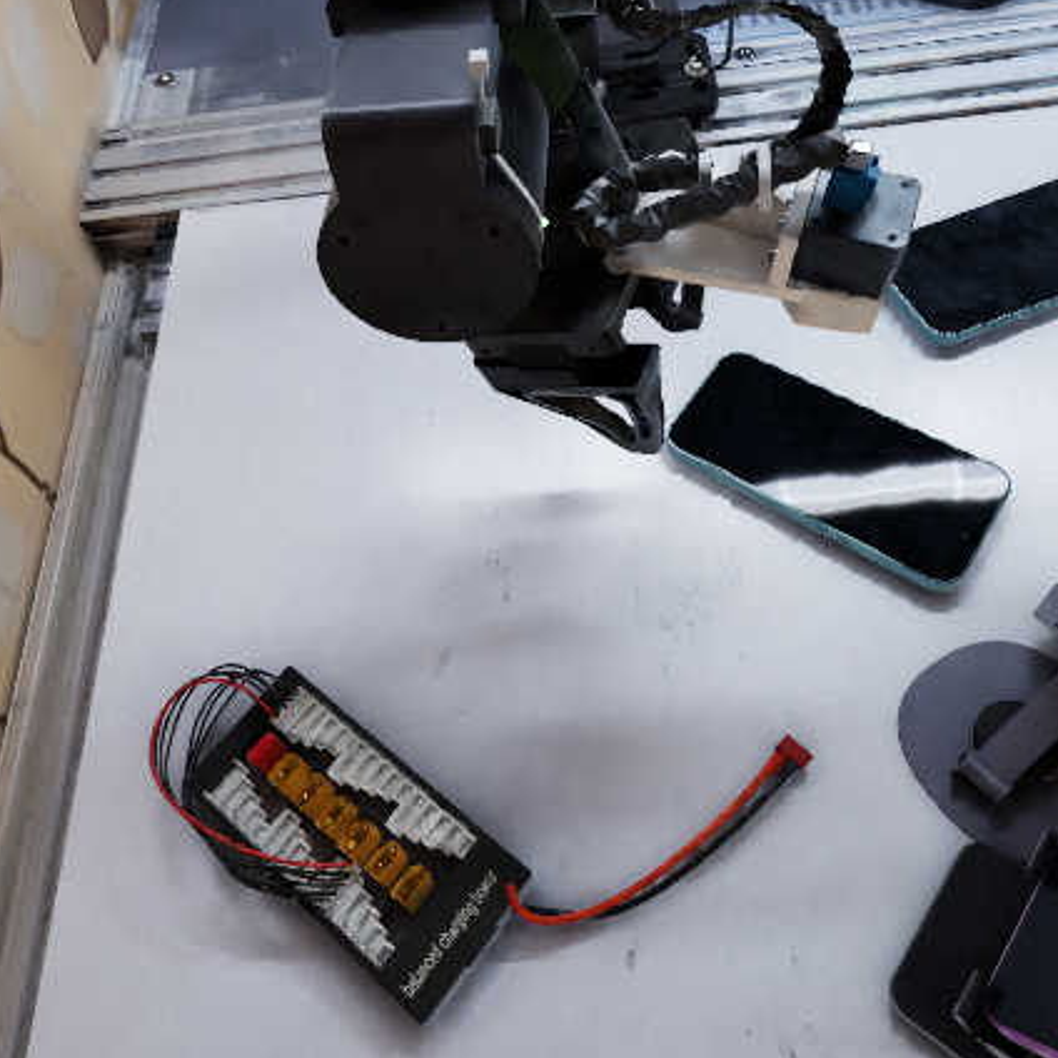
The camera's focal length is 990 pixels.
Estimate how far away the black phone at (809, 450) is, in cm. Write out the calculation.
Physical size ≈ 14.5 cm
Edge pixels: (694, 392), (985, 538)
Size in pixels = √((985 - 694)² + (538 - 392)²) = 326 px
Distance from the camera = focal length × physical size / size in pixels = 990 × 14.5 / 326 = 44.0 cm
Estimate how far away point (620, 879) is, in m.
0.392
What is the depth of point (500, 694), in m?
0.439
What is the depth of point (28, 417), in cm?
56.7
